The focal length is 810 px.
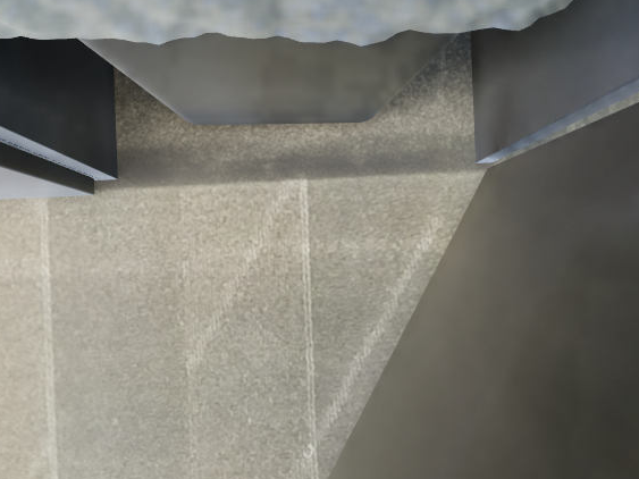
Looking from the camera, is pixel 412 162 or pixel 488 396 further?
pixel 412 162

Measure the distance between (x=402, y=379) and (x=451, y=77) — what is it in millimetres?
377

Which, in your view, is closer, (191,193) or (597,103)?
(597,103)

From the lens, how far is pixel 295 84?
682mm

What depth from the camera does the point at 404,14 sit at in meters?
0.38

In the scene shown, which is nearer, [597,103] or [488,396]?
[488,396]

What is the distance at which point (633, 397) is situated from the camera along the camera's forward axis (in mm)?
334

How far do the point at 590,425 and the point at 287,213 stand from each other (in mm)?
622

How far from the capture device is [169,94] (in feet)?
2.38

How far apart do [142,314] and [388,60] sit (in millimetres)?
487

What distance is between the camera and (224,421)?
0.94 meters

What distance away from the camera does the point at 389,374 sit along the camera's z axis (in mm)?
850

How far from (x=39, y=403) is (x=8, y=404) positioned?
38mm

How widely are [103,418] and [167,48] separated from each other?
0.55 metres

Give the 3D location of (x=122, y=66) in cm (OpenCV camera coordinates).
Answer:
(-14.9, -13.0, 59.9)

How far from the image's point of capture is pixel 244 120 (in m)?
0.92

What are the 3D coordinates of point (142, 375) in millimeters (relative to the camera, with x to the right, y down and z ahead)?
(-210, 161, 937)

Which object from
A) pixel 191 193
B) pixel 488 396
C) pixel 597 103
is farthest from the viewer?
pixel 191 193

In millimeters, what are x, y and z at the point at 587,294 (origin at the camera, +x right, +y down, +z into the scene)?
(139, 29, 439)

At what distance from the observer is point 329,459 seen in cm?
94.1

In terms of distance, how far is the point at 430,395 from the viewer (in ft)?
2.11

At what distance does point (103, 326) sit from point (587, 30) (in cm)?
61.3

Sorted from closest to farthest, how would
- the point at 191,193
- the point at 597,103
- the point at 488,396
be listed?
the point at 488,396
the point at 597,103
the point at 191,193
